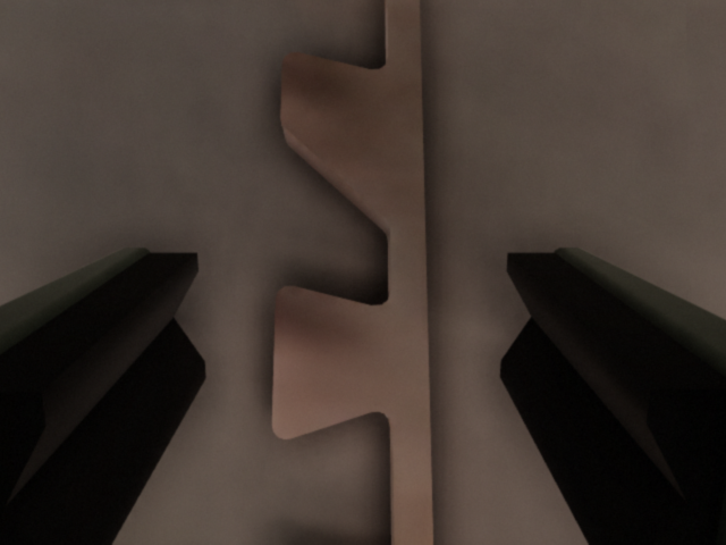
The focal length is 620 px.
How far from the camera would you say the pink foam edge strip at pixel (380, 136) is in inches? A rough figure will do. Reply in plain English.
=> The photo places the pink foam edge strip at pixel (380, 136) at a depth of 5 in.
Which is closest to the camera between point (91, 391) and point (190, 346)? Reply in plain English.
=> In this photo, of point (91, 391) and point (190, 346), the one closer to the camera is point (91, 391).
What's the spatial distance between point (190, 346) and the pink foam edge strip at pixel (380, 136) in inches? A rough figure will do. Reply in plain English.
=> A straight line from point (190, 346) to the pink foam edge strip at pixel (380, 136) would be 2 in long.
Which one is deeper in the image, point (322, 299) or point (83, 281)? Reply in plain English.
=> Of the two, point (83, 281) and point (322, 299), the farther is point (322, 299).
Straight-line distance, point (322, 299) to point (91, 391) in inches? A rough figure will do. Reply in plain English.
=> In the real scene, point (322, 299) and point (91, 391) are separated by 2 in, point to point.
